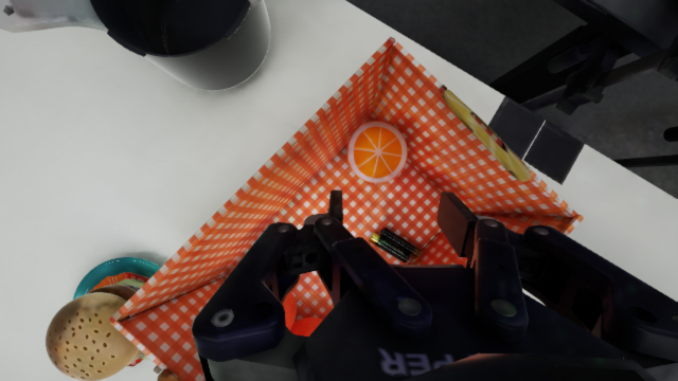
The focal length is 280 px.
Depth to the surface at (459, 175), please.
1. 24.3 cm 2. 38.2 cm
1. 24.3 cm

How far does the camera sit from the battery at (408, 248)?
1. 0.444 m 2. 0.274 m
2. 0.274 m

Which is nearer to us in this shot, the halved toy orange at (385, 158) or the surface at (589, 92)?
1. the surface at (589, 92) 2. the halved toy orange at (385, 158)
2. the halved toy orange at (385, 158)

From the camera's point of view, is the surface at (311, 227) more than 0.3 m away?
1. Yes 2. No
2. No

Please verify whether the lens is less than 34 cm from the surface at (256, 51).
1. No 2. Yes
2. Yes

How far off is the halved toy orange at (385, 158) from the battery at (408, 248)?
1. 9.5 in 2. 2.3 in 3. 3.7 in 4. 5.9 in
3. 3.7 in

